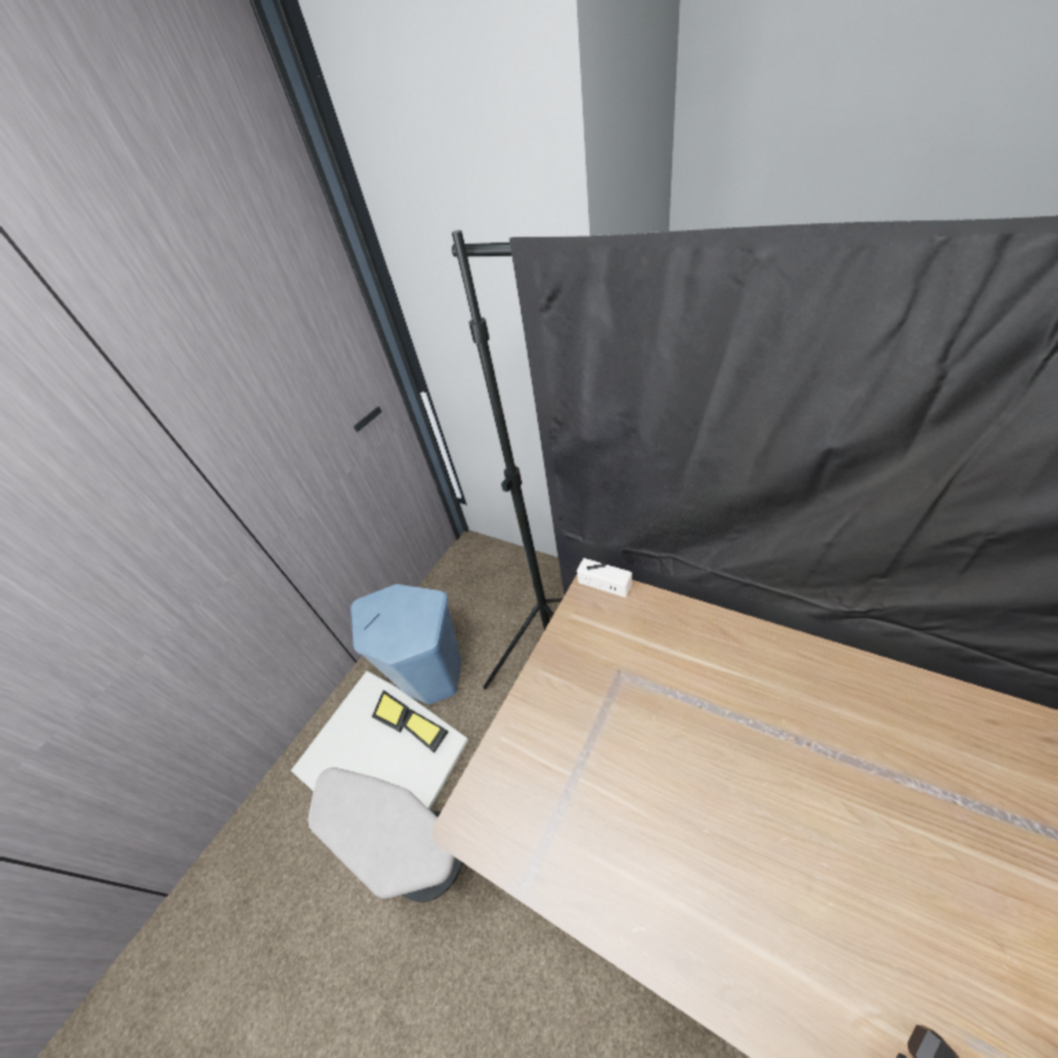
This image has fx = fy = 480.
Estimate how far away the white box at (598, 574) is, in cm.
119.1
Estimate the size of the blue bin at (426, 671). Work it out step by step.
Actual span ≈ 46.6 cm
Edge pixels: (392, 585), (417, 699)
Apparent span = √((417 - 392)² + (699 - 585)²) = 117 px
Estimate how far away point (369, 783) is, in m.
1.289
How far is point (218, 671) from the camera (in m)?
1.536
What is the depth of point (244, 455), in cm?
143.5
